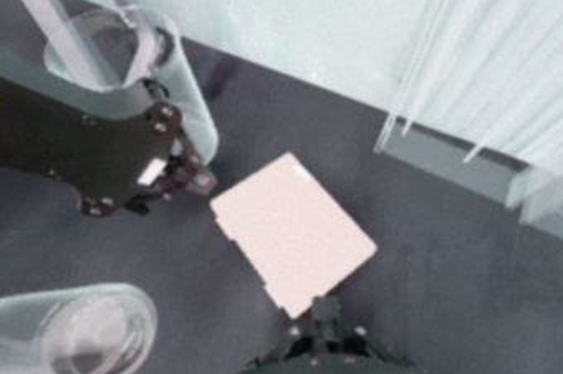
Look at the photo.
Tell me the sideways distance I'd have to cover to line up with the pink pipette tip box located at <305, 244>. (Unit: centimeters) left by 1.2 cm
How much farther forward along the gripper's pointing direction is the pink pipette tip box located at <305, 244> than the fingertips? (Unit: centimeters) about 4.2 cm
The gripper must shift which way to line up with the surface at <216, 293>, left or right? left
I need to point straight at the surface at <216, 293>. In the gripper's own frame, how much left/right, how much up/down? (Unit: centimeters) left by 9.4 cm and down by 3.7 cm
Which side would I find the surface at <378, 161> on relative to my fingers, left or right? right
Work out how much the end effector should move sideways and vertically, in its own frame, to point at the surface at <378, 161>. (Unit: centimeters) right by 7.0 cm and up by 6.4 cm
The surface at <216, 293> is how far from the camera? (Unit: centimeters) about 24.3 cm
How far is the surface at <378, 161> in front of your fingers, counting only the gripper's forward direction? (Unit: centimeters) about 16.6 cm
